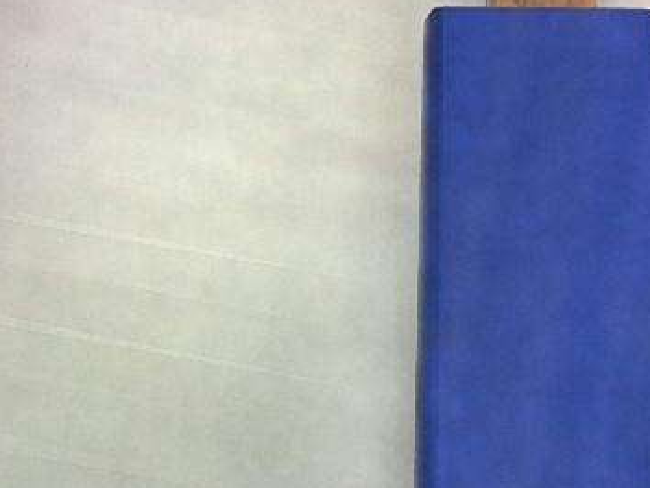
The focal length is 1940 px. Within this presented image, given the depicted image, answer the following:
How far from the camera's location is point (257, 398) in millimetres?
268

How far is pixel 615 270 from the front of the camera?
236 mm

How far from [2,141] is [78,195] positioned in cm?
1.8

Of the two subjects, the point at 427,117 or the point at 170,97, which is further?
the point at 170,97

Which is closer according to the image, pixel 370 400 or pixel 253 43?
pixel 370 400

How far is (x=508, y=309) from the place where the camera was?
231 millimetres

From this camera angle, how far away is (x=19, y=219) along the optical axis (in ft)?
0.965

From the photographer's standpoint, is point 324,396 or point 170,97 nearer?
point 324,396

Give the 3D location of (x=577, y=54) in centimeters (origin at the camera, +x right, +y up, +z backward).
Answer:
(3.4, 2.6, -26.4)

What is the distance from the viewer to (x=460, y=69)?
263 millimetres

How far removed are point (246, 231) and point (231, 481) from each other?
0.154 ft

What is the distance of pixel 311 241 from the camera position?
289mm

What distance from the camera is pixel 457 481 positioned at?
8.41 inches

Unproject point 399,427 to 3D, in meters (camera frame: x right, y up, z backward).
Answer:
(0.010, -0.025, -0.264)

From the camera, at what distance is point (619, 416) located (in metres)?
0.219

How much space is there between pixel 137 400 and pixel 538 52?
0.073m

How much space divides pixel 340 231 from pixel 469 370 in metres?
0.069
